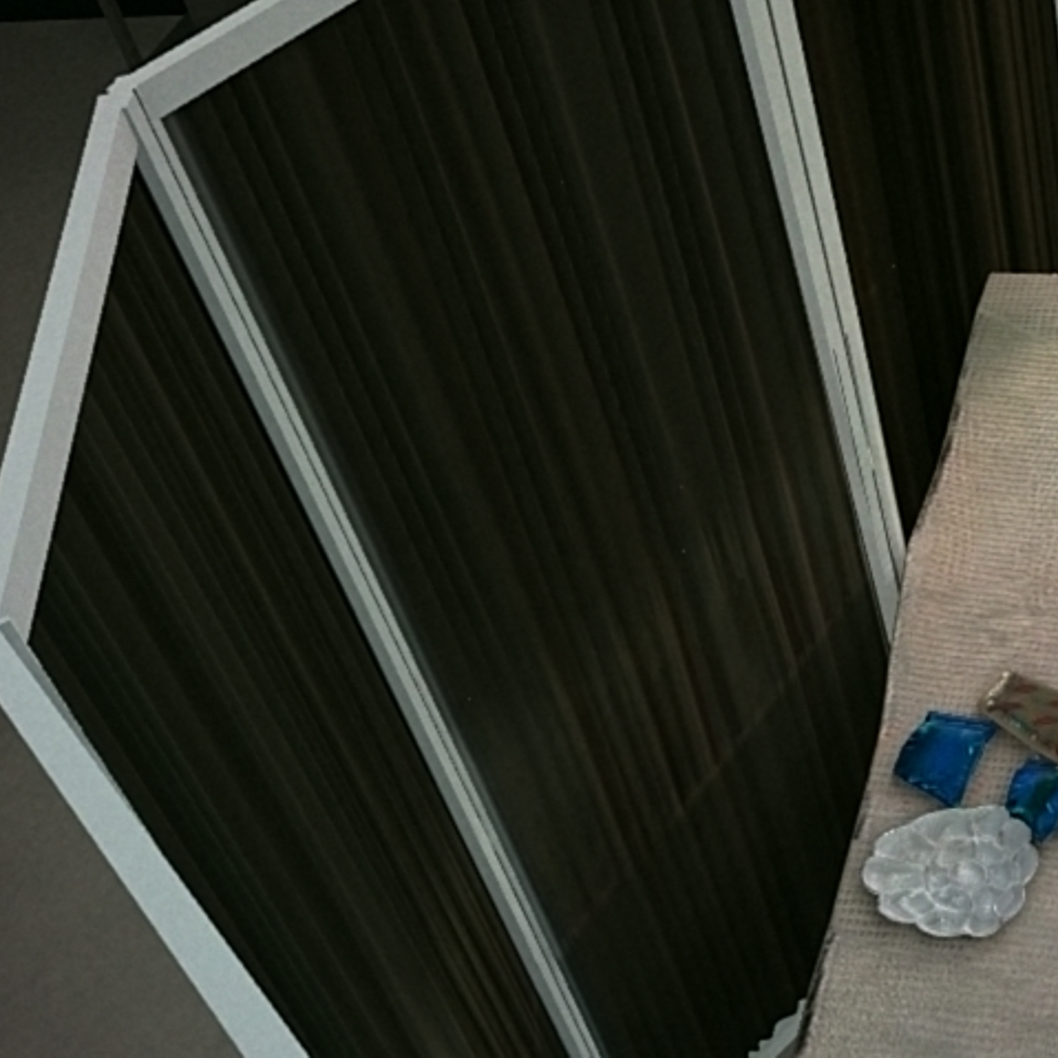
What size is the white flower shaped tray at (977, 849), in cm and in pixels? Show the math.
Actual size ≈ 18.4 cm
Edge pixels: (859, 870), (1035, 870)
Size in the image = 1035 - 859 = 176 px
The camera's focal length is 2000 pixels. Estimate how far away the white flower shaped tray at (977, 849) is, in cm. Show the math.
Distance from the camera = focal length × actual size / size in the image = 2000 × 18.4 / 176 = 209.1 cm
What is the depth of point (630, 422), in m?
2.029
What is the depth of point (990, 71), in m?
2.911
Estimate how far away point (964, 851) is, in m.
2.108
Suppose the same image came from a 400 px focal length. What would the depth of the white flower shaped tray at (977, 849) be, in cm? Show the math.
Distance from the camera = focal length × actual size / size in the image = 400 × 18.4 / 176 = 41.8 cm
